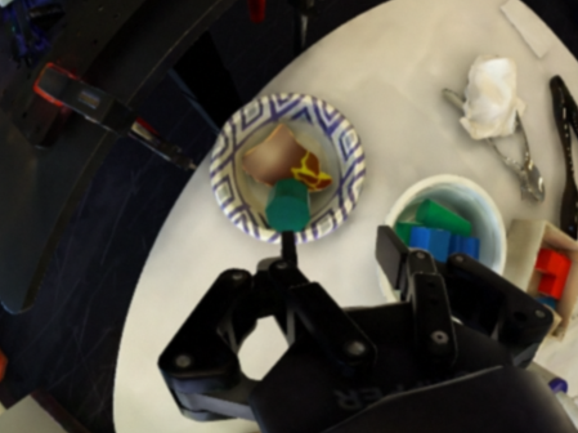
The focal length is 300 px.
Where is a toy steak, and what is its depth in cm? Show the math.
Location: (277, 146)
Edges: (269, 186), (307, 150)
Span in pixels = sqrt((307 - 269)**2 + (186 - 150)**2) = 52 px
True span ~ 5.4 cm
Distance = focal length * true span / span in pixels = 300 * 5.4 / 52 = 31.2 cm
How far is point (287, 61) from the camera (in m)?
1.049
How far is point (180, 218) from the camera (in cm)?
31.9
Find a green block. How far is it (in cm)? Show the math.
Location: (278, 211)
Edges: (266, 205), (310, 205)
Span in pixels = 310 - 266 = 44 px
True span ~ 3.8 cm
Distance = focal length * true span / span in pixels = 300 * 3.8 / 44 = 25.9 cm
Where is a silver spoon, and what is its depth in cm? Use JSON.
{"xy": [534, 184], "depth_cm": 30.6}
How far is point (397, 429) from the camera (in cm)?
3.6
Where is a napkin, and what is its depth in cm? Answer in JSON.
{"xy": [500, 80], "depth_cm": 26.7}
